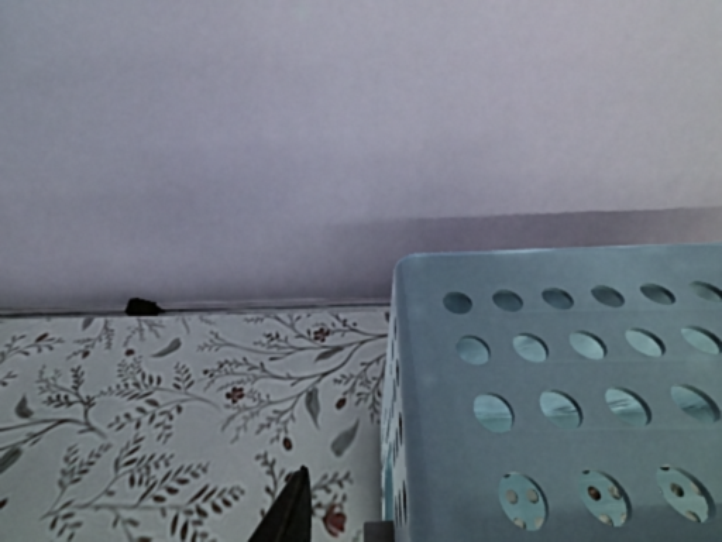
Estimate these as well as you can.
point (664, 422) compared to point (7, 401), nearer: point (664, 422)
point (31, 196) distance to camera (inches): 9.2
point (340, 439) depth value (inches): 9.4
